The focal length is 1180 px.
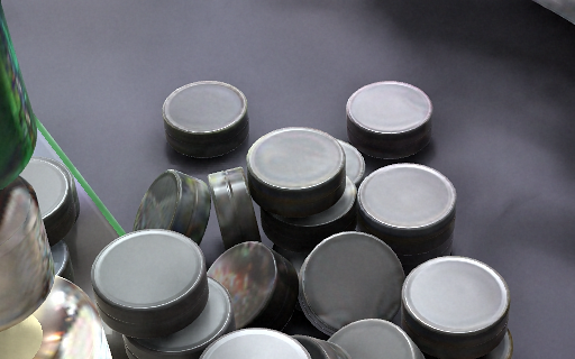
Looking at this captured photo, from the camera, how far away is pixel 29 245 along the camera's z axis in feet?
0.95

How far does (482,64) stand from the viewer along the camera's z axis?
1.620 feet

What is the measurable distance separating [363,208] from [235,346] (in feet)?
0.27

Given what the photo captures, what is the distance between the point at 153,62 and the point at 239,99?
0.201 ft

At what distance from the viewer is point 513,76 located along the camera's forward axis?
487 mm

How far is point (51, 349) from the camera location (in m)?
0.32

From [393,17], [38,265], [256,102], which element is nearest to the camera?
[38,265]

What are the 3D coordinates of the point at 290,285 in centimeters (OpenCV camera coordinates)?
(0.1, 3.4, 37.5)

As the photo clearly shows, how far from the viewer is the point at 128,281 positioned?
1.117 ft

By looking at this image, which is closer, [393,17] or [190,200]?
[190,200]

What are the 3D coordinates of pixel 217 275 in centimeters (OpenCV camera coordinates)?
(-2.3, 3.2, 38.8)

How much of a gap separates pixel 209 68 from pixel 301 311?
0.14 meters

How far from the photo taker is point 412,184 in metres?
0.40

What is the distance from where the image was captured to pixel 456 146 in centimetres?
45.7

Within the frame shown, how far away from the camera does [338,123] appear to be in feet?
1.55

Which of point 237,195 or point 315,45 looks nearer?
point 237,195

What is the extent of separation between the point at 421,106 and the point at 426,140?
0.044ft
